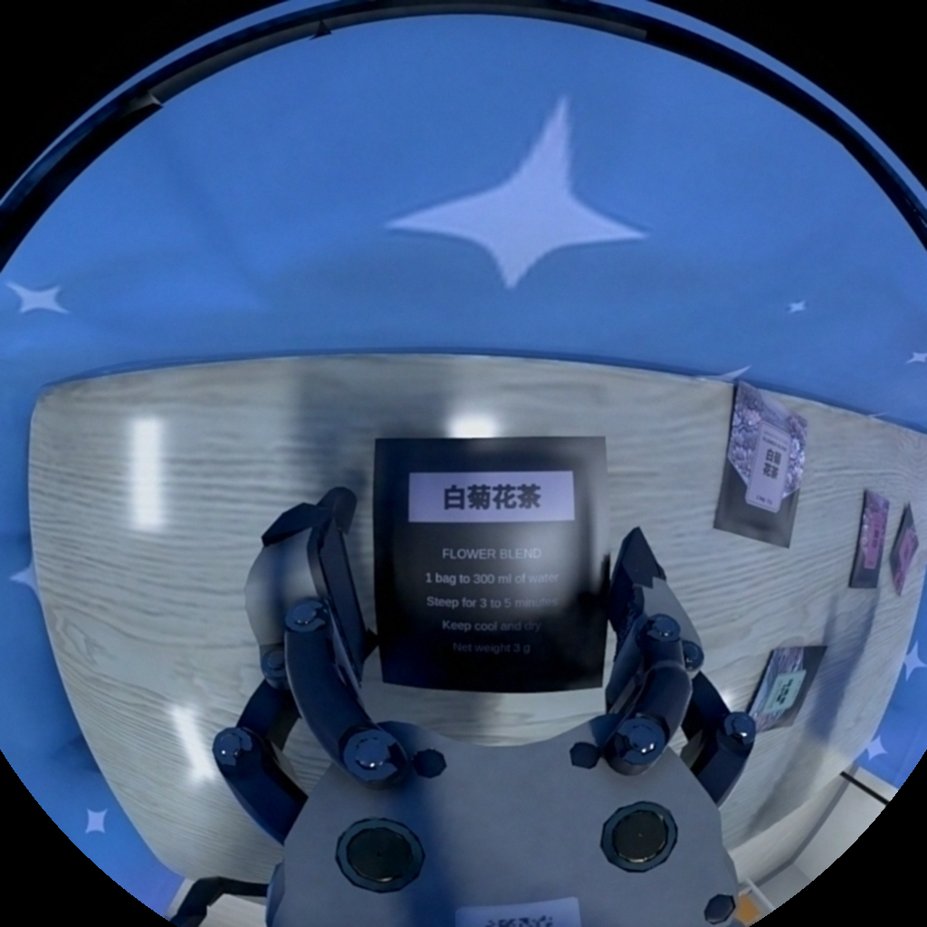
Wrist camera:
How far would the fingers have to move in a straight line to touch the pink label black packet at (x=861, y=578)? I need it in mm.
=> Around 365 mm, I'd say.
